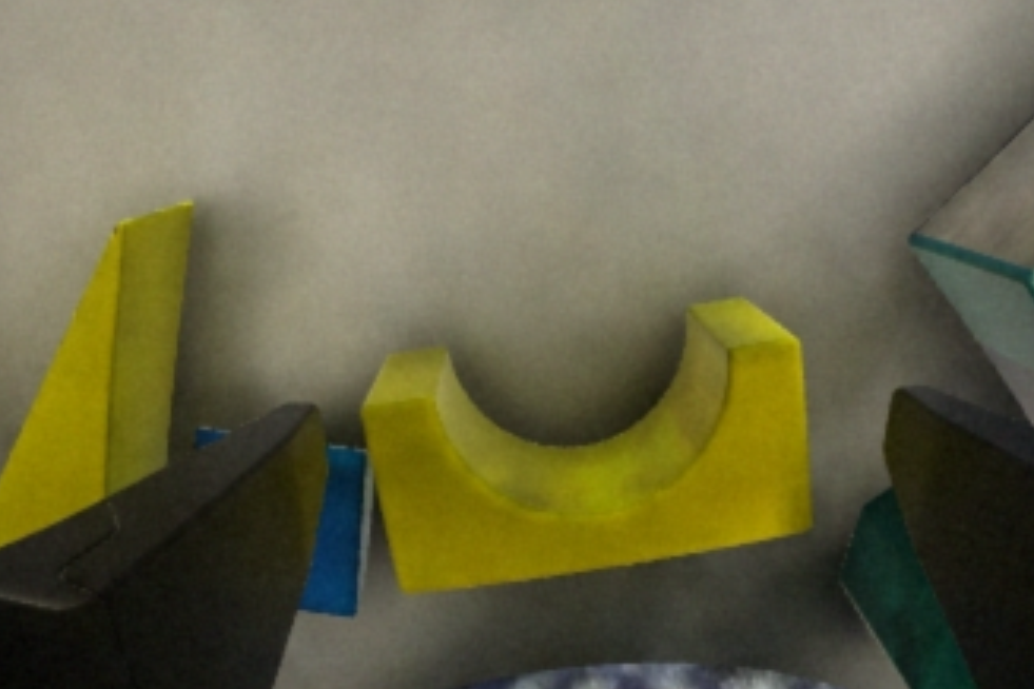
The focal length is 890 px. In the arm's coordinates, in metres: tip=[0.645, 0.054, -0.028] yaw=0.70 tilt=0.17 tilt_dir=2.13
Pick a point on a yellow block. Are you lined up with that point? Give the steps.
Yellow block: pixel (716, 428)
Spot straight below the gripper: (586, 356)
Gap right in the picture ≈ 0.015 m
Gap up in the picture ≈ -0.002 m
Picture right, in the arm's axes = (cos(yaw), sin(yaw)) = (cos(0.70), sin(0.70)) = (0.765, 0.644)
Picture up, in the arm's axes = (-sin(yaw), cos(yaw)) = (-0.644, 0.765)
Move = gap right × picture right + gap up × picture up = 0.015 × (0.765, 0.644) + (-0.002) × (-0.644, 0.765) = (0.013, 0.008) m
New position = tip + move = (0.645, 0.054) + (0.013, 0.008) = (0.658, 0.062) m
Length of the move = √(0.013² + 0.008²) = 0.015 m
Lined up (within 0.02 m)? 0.015 < 0.02, so yes
